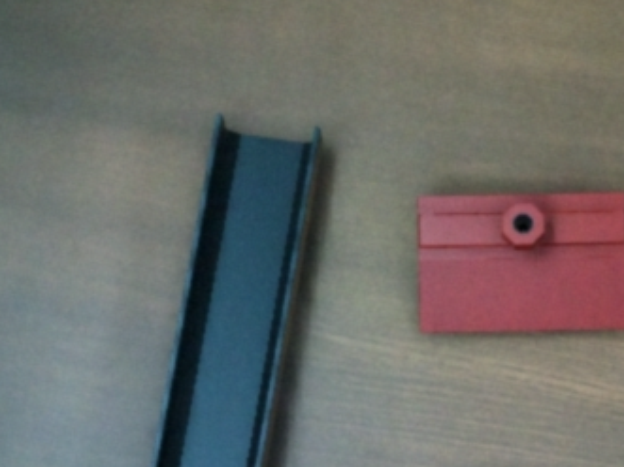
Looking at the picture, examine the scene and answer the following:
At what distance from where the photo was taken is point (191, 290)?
4.705 ft

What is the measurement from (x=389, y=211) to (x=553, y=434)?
151 millimetres

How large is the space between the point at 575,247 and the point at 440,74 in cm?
13.2

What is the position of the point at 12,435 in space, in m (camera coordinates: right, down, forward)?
(-0.158, 0.107, 1.441)

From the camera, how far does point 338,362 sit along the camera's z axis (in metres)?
1.443

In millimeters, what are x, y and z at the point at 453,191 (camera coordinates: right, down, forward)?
(76, -23, 1469)

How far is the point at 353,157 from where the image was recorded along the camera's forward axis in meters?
1.478

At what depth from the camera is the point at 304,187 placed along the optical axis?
4.728 feet

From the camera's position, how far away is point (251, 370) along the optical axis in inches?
56.73

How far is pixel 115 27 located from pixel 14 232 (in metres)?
0.129

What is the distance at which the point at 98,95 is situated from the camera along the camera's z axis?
1498mm

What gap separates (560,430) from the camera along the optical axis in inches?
56.07

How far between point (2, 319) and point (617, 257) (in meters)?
0.329

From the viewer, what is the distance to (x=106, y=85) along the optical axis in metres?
1.500

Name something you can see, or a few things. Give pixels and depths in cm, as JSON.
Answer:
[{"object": "gutter", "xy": [272, 225], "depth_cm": 146.5}, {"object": "ridge tile", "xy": [474, 257], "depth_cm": 143.0}]
